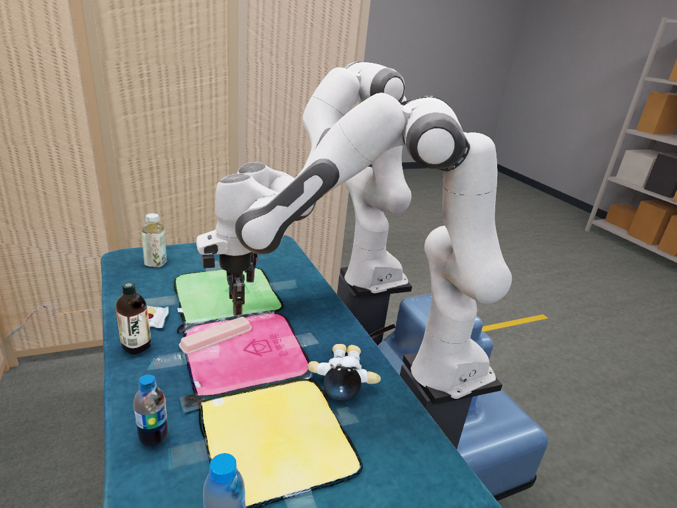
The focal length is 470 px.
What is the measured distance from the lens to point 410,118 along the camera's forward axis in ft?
2.986

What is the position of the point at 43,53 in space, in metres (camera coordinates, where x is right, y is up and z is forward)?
(-1.037, 0.703, 1.658)

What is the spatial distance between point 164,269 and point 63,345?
97.3 centimetres

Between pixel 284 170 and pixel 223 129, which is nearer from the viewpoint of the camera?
pixel 223 129

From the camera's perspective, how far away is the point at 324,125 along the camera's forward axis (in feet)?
4.027

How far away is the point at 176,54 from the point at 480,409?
1.720m

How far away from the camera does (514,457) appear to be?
1.527m

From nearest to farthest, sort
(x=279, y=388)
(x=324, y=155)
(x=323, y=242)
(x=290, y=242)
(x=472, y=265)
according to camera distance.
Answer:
(x=324, y=155) < (x=472, y=265) < (x=279, y=388) < (x=290, y=242) < (x=323, y=242)

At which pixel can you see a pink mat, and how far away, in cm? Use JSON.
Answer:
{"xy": [278, 344], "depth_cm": 130.4}

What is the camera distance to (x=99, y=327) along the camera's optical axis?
221.9 cm

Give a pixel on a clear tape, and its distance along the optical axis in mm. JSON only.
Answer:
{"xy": [178, 459], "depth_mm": 954}

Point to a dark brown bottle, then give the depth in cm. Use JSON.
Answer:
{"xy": [133, 340], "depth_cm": 118.8}

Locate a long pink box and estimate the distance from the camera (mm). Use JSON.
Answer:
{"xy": [224, 329], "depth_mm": 1300}

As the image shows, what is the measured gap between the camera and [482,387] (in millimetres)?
1207

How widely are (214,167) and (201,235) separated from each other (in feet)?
3.303

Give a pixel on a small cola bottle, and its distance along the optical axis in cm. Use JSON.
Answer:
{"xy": [155, 399], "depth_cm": 92.6}

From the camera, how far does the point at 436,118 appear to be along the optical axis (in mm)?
850

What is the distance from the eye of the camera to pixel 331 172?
921mm

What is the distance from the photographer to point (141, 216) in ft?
6.699

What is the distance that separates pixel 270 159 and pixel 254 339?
1.027 meters

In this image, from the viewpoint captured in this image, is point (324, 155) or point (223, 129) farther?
point (223, 129)

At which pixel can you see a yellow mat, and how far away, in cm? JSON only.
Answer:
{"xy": [242, 424], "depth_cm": 104.5}

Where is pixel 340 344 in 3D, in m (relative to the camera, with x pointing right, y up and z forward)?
(0.006, -0.240, 1.247)
